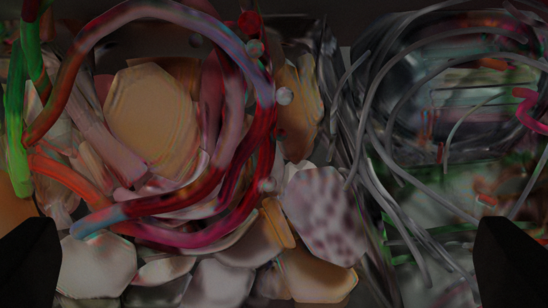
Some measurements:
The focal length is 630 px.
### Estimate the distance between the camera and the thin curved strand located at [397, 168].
302 mm

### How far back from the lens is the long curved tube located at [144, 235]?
333 mm

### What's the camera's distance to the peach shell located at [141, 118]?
341 mm

